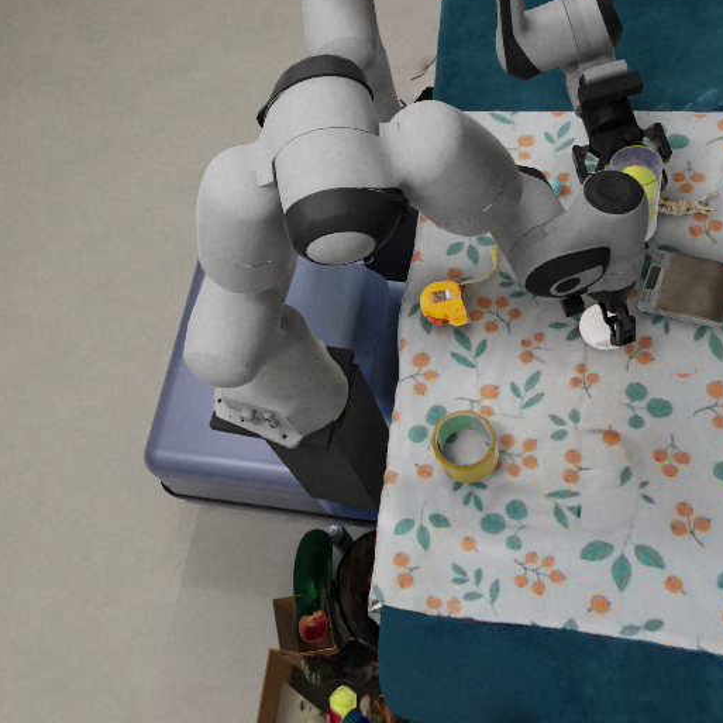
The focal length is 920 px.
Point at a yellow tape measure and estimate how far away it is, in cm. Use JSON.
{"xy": [440, 310], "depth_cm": 147.3}
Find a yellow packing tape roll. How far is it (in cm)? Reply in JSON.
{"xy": [464, 472], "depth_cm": 132.6}
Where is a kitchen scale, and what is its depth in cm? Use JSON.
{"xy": [674, 281], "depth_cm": 140.8}
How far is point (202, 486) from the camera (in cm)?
199.1
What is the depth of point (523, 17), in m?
1.367
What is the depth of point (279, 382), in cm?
132.1
